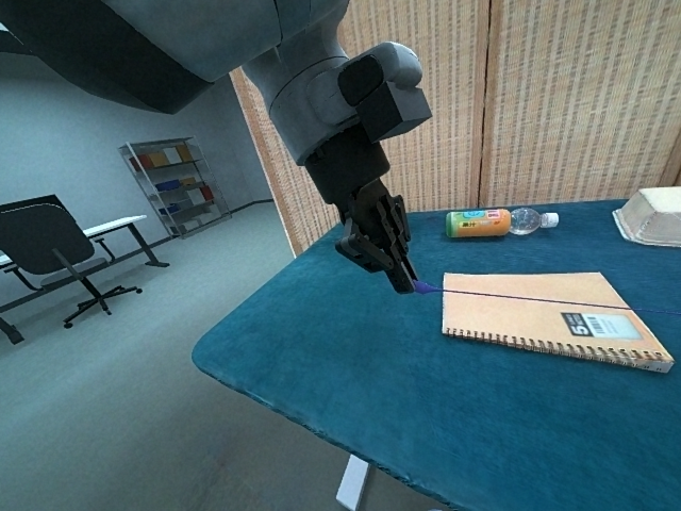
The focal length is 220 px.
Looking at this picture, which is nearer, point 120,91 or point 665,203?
point 120,91

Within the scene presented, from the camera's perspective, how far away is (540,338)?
10.65 inches

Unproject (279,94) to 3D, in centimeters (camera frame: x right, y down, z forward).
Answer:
(-4.9, -12.8, 17.6)

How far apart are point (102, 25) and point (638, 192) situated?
0.788m

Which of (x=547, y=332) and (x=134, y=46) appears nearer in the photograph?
(x=134, y=46)

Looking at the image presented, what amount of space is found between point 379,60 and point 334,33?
0.058 metres

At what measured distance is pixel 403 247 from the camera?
24.6 cm

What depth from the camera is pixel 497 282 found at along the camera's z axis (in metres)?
0.370

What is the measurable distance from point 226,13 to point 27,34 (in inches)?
3.06

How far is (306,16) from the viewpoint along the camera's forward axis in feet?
0.420

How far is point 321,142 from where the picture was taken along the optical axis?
188mm

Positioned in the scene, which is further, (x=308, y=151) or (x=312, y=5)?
(x=308, y=151)

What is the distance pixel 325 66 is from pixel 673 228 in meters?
0.603

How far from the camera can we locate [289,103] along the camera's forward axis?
17.6 cm

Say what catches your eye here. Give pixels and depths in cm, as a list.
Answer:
- orange juice bottle (467,221): 51.3 cm
- purple strip (434,289): 24.1 cm

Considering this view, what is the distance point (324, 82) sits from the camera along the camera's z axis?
16.2 cm

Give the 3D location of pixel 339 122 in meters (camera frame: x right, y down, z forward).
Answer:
(0.000, -0.104, 0.175)

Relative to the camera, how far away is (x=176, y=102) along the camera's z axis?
0.131 m
